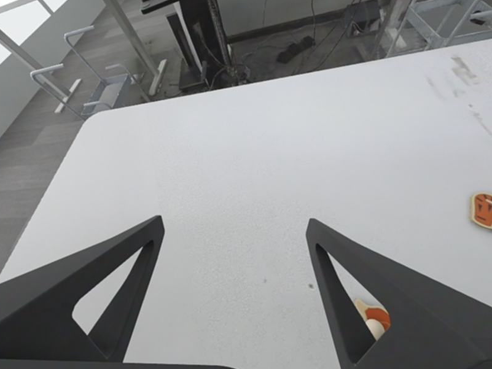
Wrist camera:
Quick one: fingertip distance to point (x=285, y=96)?
(a) 266 mm
(b) 124 mm
Answer: a
How far laterally do the gripper fingers have to travel to be aligned with point (x=476, y=223)?
(a) left: 222 mm
(b) right: 222 mm
Answer: b
How far ahead of the fingertips, along the gripper's axis, is point (x=339, y=166)?
(a) 59 mm
(b) 124 mm
Answer: b
Tool tip moves 22 mm along its heading. Still short of point (x=476, y=223) afterwards?
(a) No
(b) Yes
Answer: b
For the next grasp on point (x=339, y=166), shift left or shift right?
(a) left
(b) right
Answer: b
